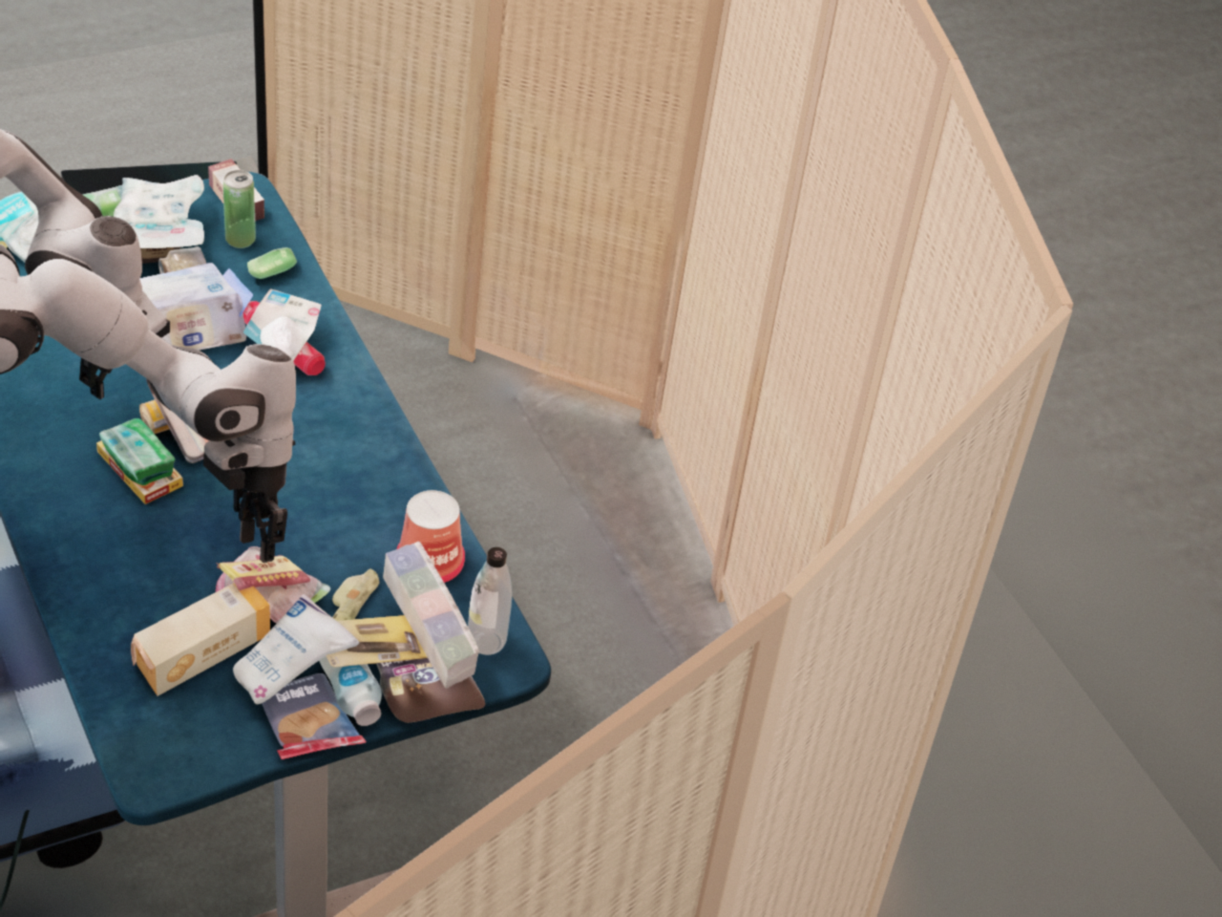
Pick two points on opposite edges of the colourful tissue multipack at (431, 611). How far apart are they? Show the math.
True size ~ 7.9 cm
Opposite edges: (410, 624), (453, 600)
Size in pixels = sqrt((453 - 410)**2 + (624 - 600)**2) = 49 px
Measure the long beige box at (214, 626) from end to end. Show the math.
True size ~ 22.0 cm
Opposite edges: (139, 668), (265, 599)
Size in pixels = sqrt((265 - 139)**2 + (668 - 599)**2) = 144 px
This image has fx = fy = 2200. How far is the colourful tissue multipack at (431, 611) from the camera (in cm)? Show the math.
Depth = focal length * true size / size in pixels = 2200 * 7.9 / 49 = 354.7 cm
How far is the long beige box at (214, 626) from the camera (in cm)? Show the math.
Depth = focal length * true size / size in pixels = 2200 * 22.0 / 144 = 336.1 cm
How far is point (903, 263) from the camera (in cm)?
340.8
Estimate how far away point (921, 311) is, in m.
3.341
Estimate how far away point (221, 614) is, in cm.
341.6
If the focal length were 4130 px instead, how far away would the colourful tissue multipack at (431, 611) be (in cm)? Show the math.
Depth = focal length * true size / size in pixels = 4130 * 7.9 / 49 = 665.9 cm
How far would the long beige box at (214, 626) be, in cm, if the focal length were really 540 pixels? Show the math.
Depth = focal length * true size / size in pixels = 540 * 22.0 / 144 = 82.5 cm
